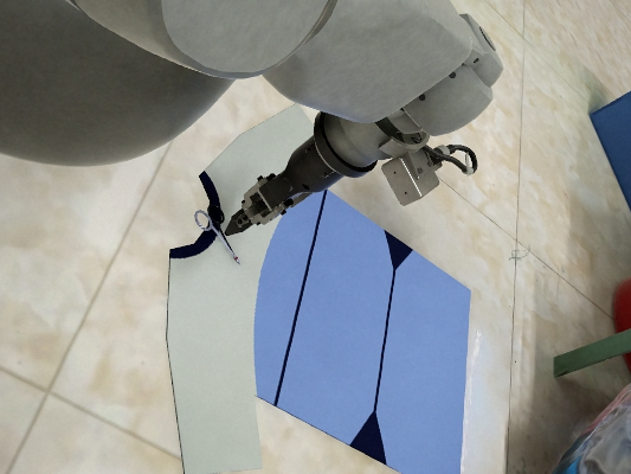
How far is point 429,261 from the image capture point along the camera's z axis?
40.91 inches

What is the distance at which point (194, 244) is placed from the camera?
78.2cm

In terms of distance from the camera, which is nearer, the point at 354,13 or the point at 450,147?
the point at 354,13

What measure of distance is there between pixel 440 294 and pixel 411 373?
0.152m

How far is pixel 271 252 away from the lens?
84.9 centimetres

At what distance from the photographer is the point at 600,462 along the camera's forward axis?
874mm

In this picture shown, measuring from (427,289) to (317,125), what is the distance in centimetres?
43.4

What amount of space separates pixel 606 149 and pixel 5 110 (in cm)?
139.5

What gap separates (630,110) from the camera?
1.591 m

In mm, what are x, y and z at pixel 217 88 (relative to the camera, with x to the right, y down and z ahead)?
(-89, -134, 647)

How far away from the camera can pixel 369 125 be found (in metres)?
0.601

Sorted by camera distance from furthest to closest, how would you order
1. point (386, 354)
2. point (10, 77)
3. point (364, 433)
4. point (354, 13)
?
point (386, 354)
point (364, 433)
point (10, 77)
point (354, 13)

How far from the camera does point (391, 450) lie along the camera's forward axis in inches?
33.13

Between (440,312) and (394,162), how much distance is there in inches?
17.30

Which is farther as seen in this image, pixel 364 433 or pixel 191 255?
pixel 364 433

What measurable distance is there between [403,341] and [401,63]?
55.4cm

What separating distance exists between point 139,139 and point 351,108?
25.1 centimetres

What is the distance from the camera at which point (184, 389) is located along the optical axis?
2.299ft

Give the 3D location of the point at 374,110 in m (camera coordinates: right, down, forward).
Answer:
(0.040, -0.086, 0.491)

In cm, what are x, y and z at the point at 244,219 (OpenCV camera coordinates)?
(-7.3, -1.8, 74.1)

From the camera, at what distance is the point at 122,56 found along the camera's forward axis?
0.542 meters

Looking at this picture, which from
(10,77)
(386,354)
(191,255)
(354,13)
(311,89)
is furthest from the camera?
(386,354)

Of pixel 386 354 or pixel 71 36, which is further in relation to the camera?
pixel 386 354
